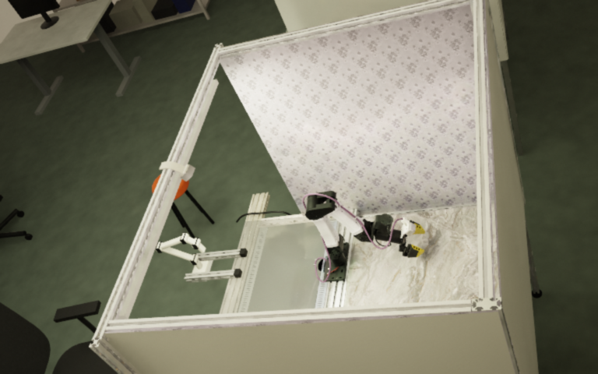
Hey, which is nearer the camera, point column 489, row 253 or point column 256, row 68?
Point column 489, row 253
Hey, which is nearer the camera, point column 285, row 38 or point column 312, row 0?
Point column 285, row 38
Hey, which is nearer the camera, point column 498, row 240 or point column 374, row 153?
Point column 498, row 240
Quick check: how far is point column 498, row 240 from point column 416, row 75? Round it. Say it as you would aloud.
One hundred thirteen centimetres
Quick check: how far is point column 256, row 68 from point column 312, row 0? Round it. Say it as you would aloud.
One hundred centimetres
Report the depth value at point column 416, row 75. Round it. Say it as you would aloud.
Two hundred forty-seven centimetres
Say how far point column 374, row 153 is from point column 489, row 253. Round it. Say it as you would aloud.
One hundred thirty-nine centimetres
